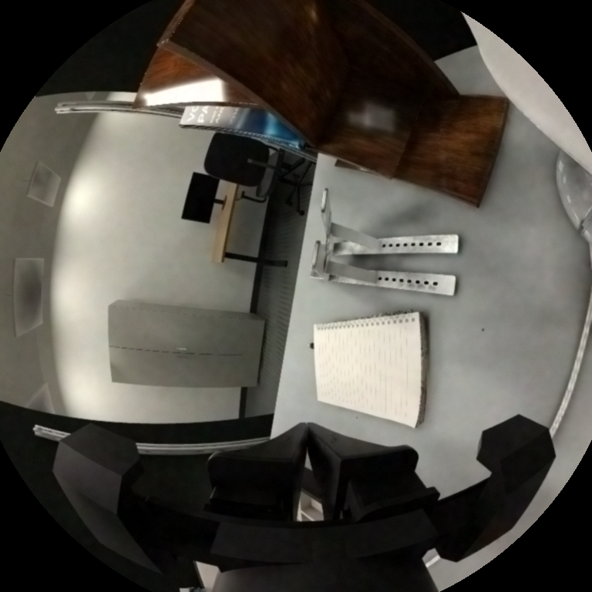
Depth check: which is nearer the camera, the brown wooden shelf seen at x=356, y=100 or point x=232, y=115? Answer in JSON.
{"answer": "brown wooden shelf seen at x=356, y=100"}
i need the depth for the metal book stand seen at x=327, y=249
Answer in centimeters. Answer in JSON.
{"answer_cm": 23}
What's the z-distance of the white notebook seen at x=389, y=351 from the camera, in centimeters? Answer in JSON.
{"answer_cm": 24}
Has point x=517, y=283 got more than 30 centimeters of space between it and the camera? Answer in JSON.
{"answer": false}
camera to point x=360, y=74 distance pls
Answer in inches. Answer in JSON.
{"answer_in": 8}
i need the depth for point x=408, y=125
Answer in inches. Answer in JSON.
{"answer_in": 8}
